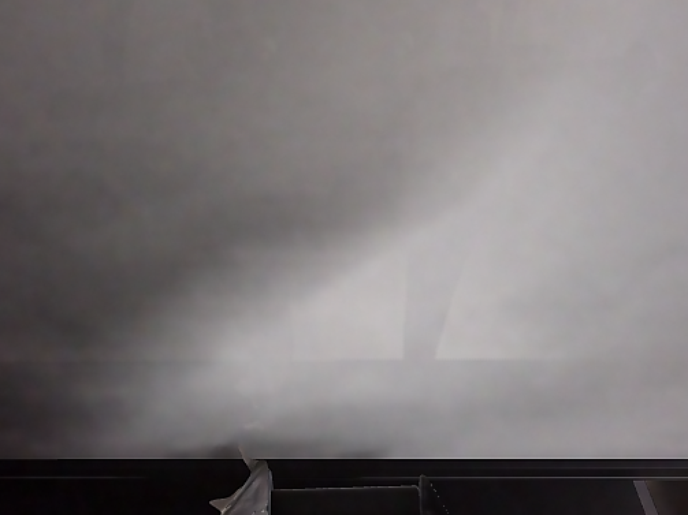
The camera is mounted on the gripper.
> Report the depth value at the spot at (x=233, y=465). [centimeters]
11.2 cm.
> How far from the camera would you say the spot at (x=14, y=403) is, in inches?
3.2 in.
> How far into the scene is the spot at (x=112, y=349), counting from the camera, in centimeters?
6.3 cm.
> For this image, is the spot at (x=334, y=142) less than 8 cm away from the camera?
Yep.
